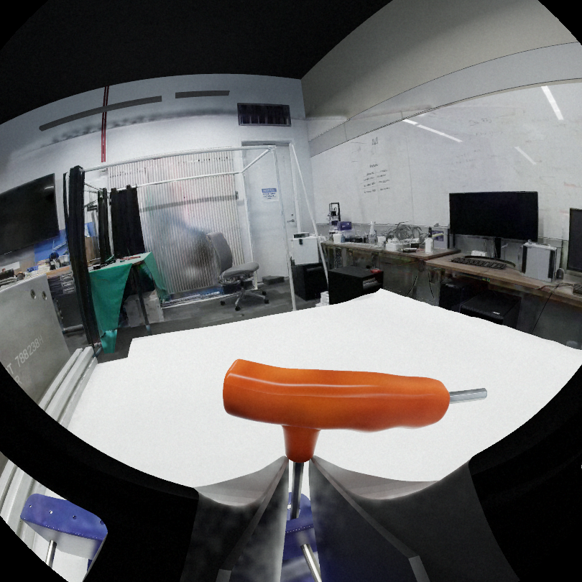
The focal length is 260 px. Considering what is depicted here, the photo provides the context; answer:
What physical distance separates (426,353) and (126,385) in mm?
471

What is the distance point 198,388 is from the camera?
13.06 inches

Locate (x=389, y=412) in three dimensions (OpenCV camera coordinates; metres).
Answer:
(0.029, 0.036, 0.067)

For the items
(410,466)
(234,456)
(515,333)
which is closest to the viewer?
(410,466)

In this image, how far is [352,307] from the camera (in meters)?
0.566

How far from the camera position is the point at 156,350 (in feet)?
1.453

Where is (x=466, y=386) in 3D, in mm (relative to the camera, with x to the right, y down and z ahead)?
(222, 123, 259)

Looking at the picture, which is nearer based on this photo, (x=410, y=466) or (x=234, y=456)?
(x=410, y=466)

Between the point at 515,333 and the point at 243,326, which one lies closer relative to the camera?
the point at 515,333

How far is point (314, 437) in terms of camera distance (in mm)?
78

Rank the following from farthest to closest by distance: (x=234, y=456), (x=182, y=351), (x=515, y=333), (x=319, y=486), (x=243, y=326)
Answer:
1. (x=243, y=326)
2. (x=182, y=351)
3. (x=515, y=333)
4. (x=234, y=456)
5. (x=319, y=486)

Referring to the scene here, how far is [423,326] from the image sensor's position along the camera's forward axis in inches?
16.90

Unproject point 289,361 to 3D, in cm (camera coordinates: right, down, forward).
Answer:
(-0.3, 10.8, 38.5)

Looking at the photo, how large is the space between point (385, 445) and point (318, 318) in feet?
1.075

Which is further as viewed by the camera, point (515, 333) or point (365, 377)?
point (515, 333)

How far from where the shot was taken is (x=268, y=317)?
543 mm

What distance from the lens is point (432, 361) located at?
0.328 metres

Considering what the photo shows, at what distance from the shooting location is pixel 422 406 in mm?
66

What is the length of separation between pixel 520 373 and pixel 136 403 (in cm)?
52.7

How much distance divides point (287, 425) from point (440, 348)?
36.8cm

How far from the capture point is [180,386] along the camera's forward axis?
33.7 cm

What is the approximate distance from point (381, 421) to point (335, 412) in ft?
0.048

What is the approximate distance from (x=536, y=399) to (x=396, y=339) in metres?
0.251
